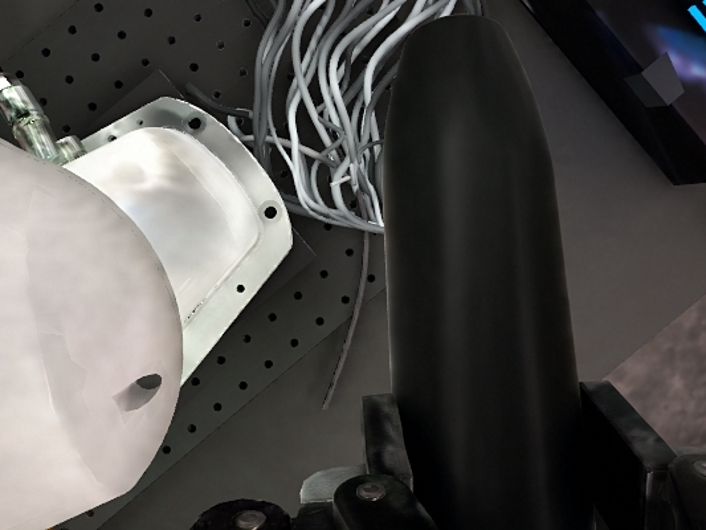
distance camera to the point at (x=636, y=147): 61.4 cm.
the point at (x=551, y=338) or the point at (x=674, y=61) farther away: The point at (x=674, y=61).
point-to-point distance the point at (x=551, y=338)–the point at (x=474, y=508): 3.6 cm.
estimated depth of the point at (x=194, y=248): 47.4 cm.
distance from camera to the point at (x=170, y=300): 22.3 cm.
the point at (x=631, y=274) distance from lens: 62.1 cm.
